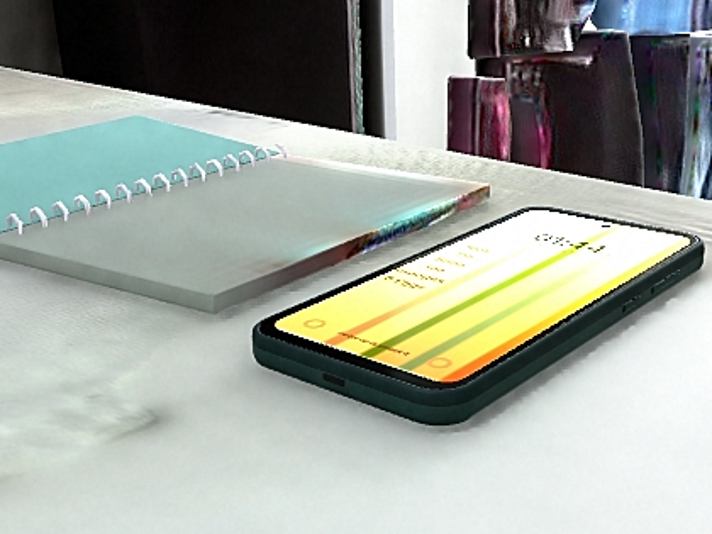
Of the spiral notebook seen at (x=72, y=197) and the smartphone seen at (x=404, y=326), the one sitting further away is the spiral notebook.
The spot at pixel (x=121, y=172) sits 51.1 centimetres from the camera.
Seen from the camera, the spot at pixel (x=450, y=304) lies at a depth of 33.0 centimetres.
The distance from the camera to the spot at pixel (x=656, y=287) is 35.2 centimetres.
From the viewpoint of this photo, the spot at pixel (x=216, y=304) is 35.3 centimetres away.
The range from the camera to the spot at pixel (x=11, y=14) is 207.1 centimetres.
